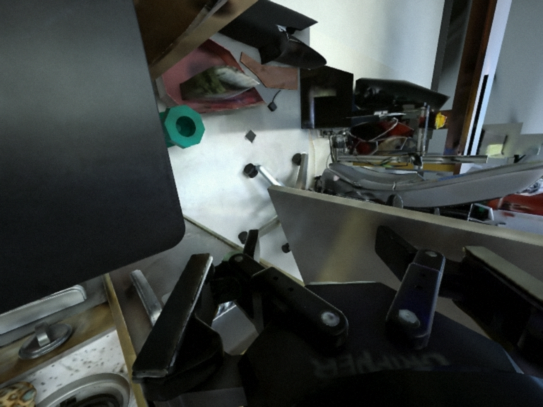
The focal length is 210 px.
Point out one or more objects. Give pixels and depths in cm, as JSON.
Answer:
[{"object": "flat brown cardboard", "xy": [288, 82], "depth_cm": 120.7}, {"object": "chair", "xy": [409, 193], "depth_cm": 89.7}, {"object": "oven knob", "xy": [34, 344], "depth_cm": 30.2}, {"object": "crumpled packaging", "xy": [210, 82], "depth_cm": 72.3}]

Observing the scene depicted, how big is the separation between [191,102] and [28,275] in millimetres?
876

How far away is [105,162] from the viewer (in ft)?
0.569

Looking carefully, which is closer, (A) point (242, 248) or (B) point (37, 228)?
(B) point (37, 228)

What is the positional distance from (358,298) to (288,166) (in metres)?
1.295

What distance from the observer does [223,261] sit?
0.396 ft

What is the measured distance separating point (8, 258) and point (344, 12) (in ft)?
6.514

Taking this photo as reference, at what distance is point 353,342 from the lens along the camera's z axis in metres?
0.067

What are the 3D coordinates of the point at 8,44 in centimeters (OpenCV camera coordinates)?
(-16.2, -9.8, 13.1)

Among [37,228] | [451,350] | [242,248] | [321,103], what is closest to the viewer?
[451,350]

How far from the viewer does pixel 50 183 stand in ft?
0.506

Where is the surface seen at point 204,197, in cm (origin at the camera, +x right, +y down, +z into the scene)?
(-31.5, -2.8, 100.0)

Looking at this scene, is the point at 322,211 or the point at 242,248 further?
the point at 242,248

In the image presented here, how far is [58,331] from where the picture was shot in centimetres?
32.1

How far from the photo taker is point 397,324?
0.217 feet

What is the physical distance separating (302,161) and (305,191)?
3.693ft

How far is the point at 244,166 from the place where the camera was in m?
1.124

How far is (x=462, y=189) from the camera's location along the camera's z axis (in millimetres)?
804
